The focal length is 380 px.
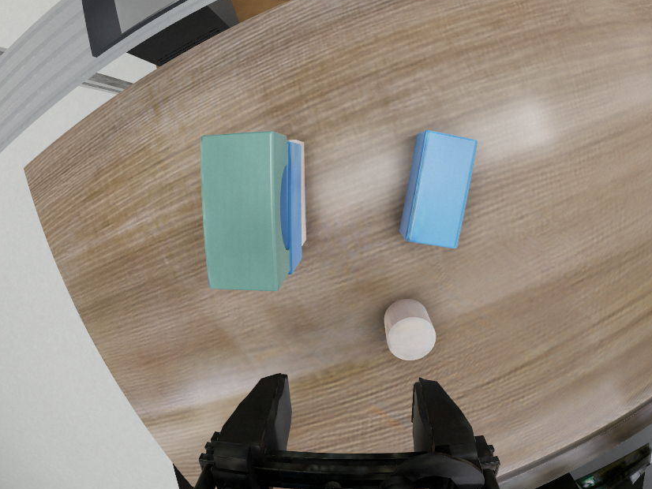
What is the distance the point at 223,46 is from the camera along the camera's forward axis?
212 mm

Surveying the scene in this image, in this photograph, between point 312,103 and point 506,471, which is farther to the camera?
point 506,471

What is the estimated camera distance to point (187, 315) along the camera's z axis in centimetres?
25.4

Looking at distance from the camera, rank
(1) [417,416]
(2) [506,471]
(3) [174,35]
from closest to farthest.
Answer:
(1) [417,416] → (2) [506,471] → (3) [174,35]

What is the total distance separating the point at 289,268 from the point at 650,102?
0.903ft

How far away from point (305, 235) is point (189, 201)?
81mm

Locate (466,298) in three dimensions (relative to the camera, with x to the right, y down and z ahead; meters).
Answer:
(0.090, 0.036, 0.233)

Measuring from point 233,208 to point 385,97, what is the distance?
12.3 cm

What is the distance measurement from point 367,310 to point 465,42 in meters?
0.18

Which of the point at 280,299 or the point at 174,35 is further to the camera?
the point at 174,35

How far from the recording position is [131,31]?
21.4cm

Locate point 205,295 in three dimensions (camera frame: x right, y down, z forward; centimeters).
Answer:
(-8.2, 3.5, 24.9)

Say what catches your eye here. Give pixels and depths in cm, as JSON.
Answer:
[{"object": "green block", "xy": [253, 211], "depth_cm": 14.1}, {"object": "natural wood cylinder", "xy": [416, 340], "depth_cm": 21.0}, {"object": "blue block", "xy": [440, 195], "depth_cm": 19.1}]

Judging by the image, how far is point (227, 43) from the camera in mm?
211

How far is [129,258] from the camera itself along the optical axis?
9.82 inches

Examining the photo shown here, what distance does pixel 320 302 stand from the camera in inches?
9.54

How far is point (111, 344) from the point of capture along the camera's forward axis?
0.27m

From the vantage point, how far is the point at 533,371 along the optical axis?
24.1cm
